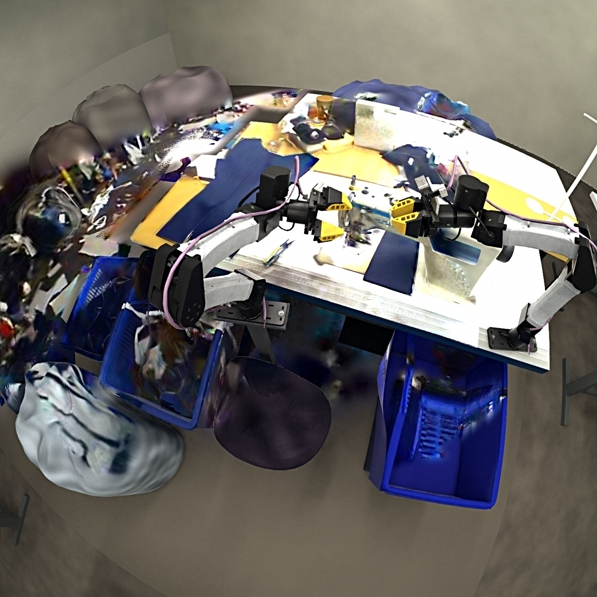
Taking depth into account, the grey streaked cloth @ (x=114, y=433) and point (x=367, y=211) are 117.9 centimeters apart.
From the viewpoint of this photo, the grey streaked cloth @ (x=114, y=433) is 91.7 centimeters away.
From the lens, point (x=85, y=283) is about 135.3 centimeters away.
